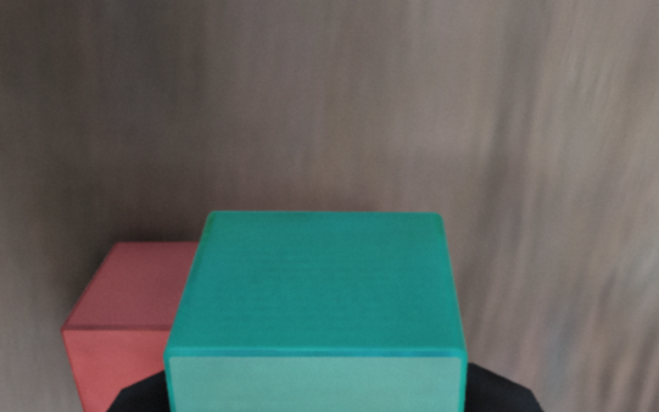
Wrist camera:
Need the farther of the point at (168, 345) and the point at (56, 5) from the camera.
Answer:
the point at (56, 5)
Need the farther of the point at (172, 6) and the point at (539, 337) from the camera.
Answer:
the point at (539, 337)
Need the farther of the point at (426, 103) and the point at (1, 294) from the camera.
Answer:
the point at (1, 294)
